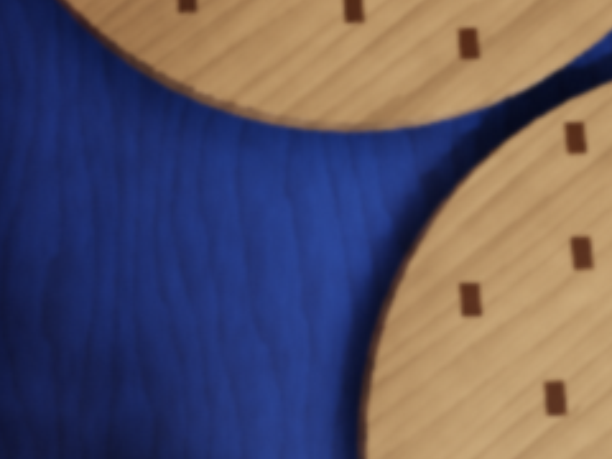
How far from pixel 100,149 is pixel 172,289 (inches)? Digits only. 1.0
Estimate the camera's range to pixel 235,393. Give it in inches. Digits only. 4.9
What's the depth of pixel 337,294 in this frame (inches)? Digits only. 5.2
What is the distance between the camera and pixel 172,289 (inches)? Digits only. 5.0
